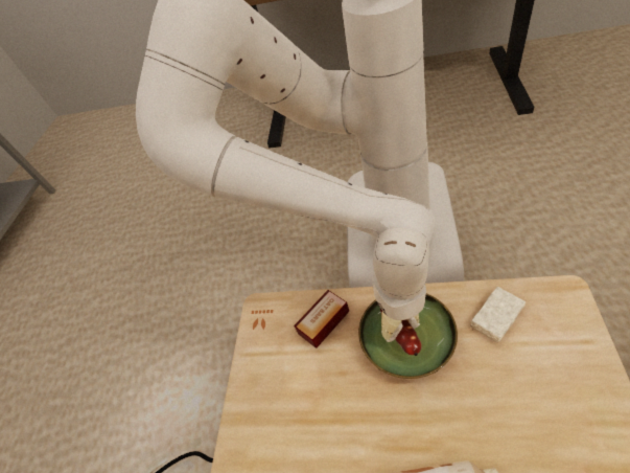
The camera depth at the small box at (325, 319) is 2.8 feet.
The direct distance between the mottled rectangular block at (490, 325) and the small box at (325, 319) works out to 1.1 feet.
Looking at the mottled rectangular block at (490, 325) and the spot at pixel (103, 454), what sits nearer the lens is the mottled rectangular block at (490, 325).
Between the spot at pixel (90, 335) and the spot at pixel (305, 337), the one that lies farther from the camera is the spot at pixel (90, 335).
Of the spot at pixel (612, 267) and the spot at pixel (47, 266), the more remote from the camera is the spot at pixel (47, 266).
From the spot at pixel (103, 454) to the spot at pixel (305, 337) it is 3.0 feet.
The spot at pixel (159, 428) has a depth from the camera of 4.1 feet.
